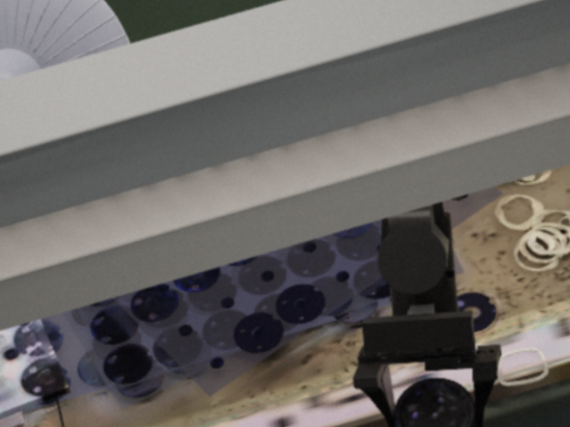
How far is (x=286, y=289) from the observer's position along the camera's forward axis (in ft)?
7.53

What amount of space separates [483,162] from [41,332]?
1433 mm

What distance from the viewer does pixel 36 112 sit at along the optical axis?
2.937ft

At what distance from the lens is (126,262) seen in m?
0.91

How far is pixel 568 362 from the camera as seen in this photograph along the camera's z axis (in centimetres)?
221.2

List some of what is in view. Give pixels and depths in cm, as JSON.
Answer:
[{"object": "translucent sheet", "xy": [115, 336], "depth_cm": 229.3}]

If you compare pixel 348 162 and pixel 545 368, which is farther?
pixel 545 368

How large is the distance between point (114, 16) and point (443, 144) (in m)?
0.97

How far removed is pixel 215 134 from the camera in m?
0.90

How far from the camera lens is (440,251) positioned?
6.383ft

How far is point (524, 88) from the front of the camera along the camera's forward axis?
3.024 feet

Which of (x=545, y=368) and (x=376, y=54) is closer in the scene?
(x=376, y=54)

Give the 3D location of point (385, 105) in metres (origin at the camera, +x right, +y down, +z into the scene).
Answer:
(0.039, -0.042, 0.916)

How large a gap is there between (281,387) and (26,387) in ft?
0.80

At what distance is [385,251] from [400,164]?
1.05 meters

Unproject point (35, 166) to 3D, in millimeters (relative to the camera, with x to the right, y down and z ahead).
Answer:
(-93, -18, 892)

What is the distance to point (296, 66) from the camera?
2.925ft

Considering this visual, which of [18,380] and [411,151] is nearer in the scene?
[411,151]
